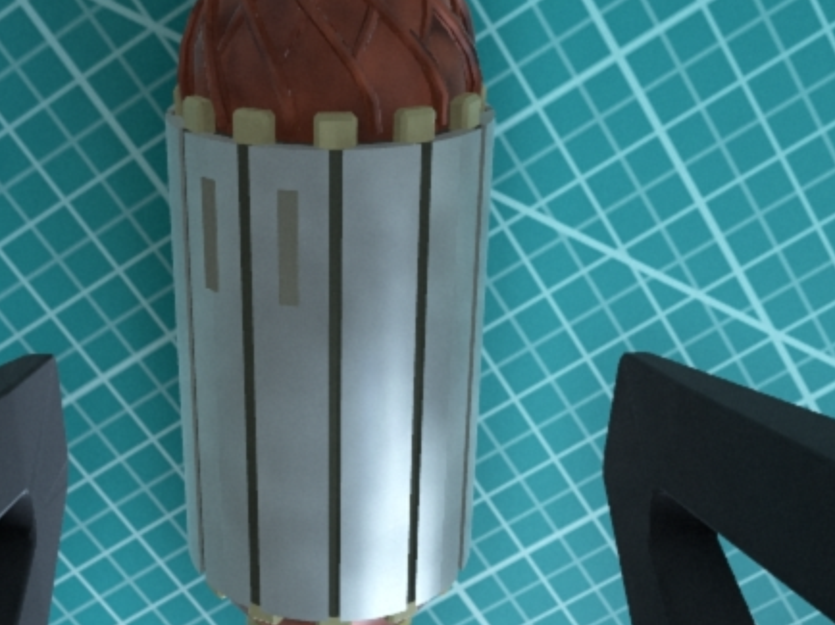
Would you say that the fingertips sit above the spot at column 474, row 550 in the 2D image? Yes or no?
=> yes
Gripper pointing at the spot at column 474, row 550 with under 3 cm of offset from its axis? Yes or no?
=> no
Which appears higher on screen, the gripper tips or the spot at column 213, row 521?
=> the gripper tips
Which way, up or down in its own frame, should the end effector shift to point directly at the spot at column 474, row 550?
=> down
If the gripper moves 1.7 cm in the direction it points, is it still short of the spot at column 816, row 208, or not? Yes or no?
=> yes
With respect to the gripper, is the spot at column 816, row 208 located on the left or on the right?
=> right
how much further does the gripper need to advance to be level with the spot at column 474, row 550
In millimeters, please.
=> 21
